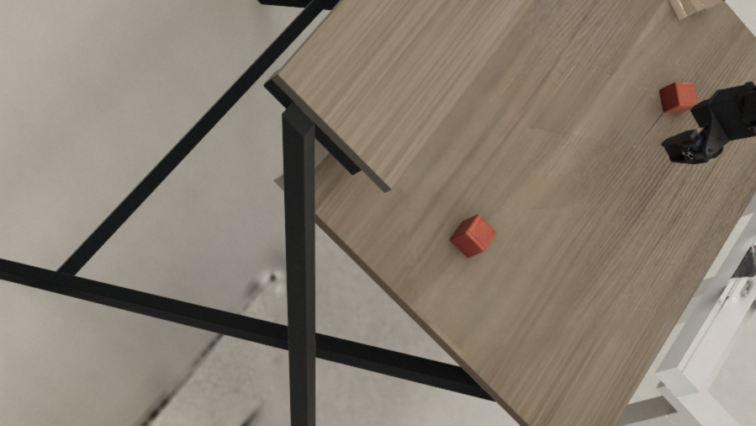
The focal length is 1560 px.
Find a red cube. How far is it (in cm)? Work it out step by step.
Location: (475, 229)
Endpoints: (459, 249), (486, 222)
Size in the image = sqrt((486 - 459)^2 + (249 - 222)^2) = 38 px
True size ≈ 4.1 cm
Depth = focal length * true size / size in the image = 1560 * 4.1 / 38 = 168.3 cm
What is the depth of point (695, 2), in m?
1.871
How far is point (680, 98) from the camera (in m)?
1.821
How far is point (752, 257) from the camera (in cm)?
186.1
